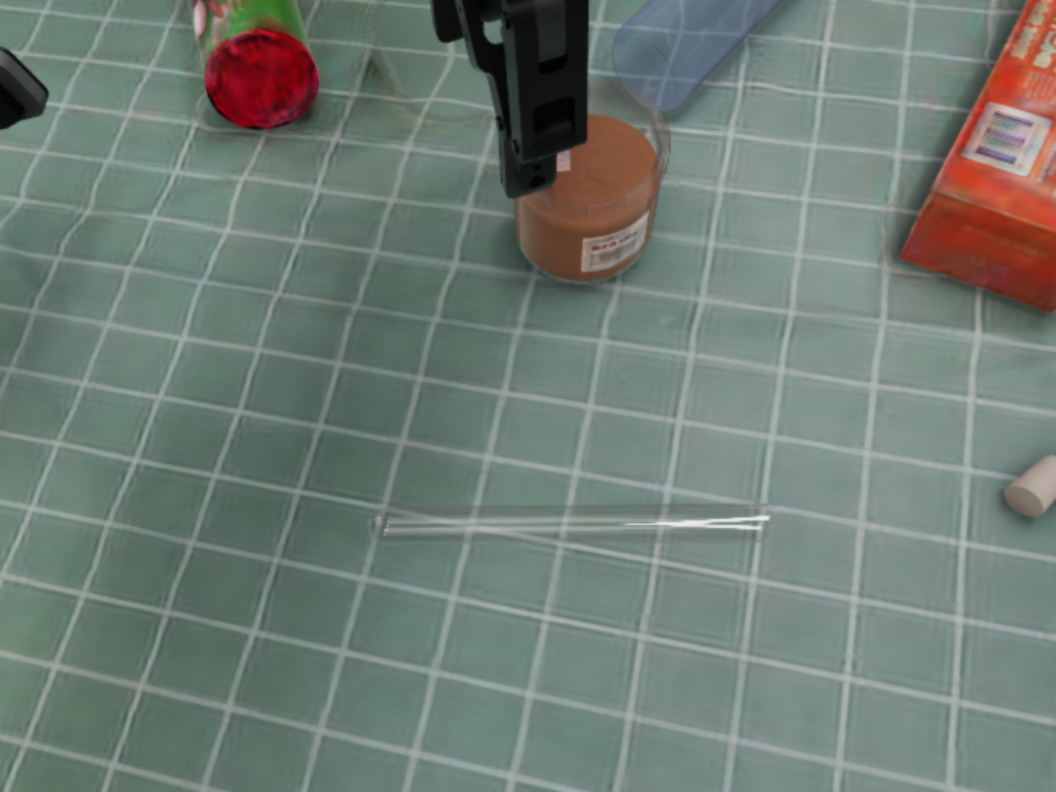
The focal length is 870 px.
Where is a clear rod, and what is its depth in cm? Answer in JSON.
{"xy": [463, 522], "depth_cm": 43.1}
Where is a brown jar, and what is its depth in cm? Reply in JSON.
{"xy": [581, 243], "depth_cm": 45.7}
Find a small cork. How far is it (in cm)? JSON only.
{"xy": [1023, 495], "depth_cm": 41.7}
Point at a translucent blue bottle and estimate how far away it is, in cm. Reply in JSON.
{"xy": [692, 37], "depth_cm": 48.4}
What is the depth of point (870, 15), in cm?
54.1
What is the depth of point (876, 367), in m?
0.461
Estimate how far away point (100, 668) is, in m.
0.443
